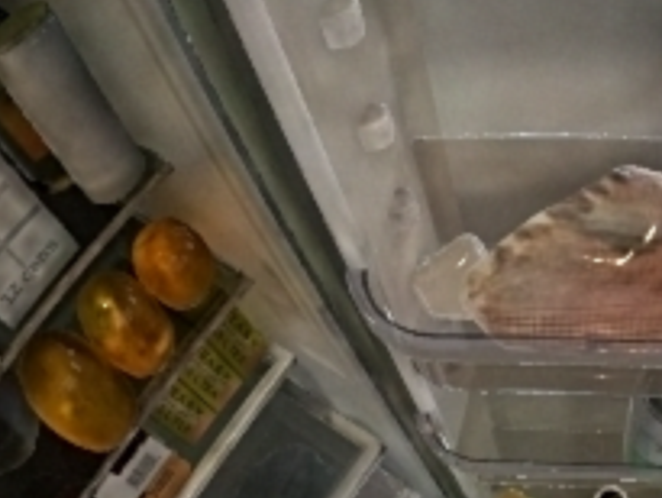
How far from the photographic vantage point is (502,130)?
0.370 meters

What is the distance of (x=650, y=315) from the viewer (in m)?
0.331

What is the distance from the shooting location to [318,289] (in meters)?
0.544

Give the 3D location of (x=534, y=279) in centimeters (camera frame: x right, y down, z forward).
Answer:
(10.7, 1.5, 34.5)

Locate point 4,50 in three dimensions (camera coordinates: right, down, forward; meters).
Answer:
(-0.224, -0.139, 0.415)

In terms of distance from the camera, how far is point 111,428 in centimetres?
56.6

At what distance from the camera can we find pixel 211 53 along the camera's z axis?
38.2cm

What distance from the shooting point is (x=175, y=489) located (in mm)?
765

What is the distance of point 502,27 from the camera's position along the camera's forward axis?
31.5 cm

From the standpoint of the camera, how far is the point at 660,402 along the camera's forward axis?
40.2 cm

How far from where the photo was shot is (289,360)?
2.678 feet
